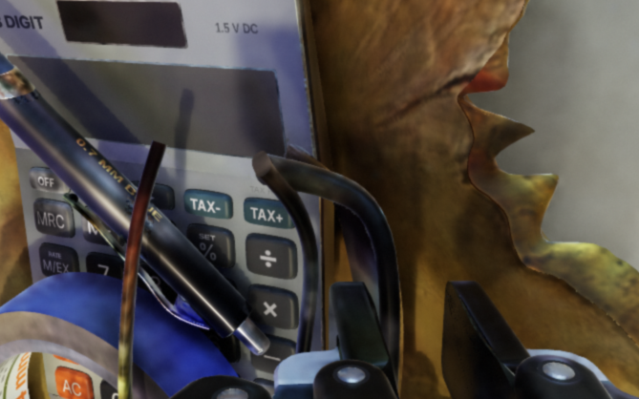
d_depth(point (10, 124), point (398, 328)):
0.028 meters.
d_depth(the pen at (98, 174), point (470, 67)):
0.042 meters.
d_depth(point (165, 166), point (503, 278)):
0.042 meters.
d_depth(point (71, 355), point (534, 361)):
0.072 meters.
